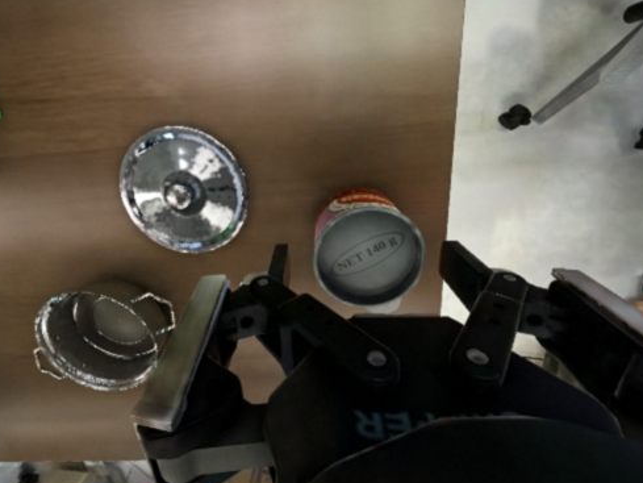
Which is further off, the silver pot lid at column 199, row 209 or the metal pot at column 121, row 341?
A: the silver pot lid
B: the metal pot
B
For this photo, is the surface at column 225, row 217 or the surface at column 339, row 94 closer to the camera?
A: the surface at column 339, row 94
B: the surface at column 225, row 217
A
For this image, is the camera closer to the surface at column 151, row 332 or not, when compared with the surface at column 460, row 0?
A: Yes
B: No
B
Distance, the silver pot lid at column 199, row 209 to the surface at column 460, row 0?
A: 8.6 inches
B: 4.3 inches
A
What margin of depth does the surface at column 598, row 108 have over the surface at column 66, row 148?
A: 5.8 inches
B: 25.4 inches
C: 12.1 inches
B
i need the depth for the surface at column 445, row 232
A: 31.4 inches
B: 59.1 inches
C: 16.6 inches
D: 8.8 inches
D
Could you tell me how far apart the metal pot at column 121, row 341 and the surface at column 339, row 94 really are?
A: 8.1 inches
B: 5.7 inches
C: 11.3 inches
C
